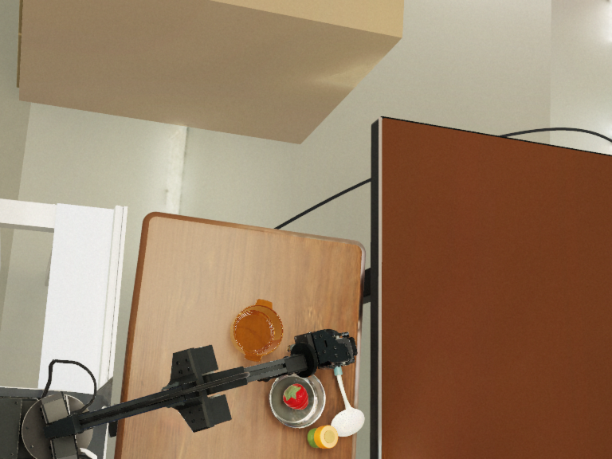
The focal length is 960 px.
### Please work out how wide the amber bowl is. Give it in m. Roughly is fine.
~0.1 m

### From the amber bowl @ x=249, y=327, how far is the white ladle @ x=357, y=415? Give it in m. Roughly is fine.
~0.2 m

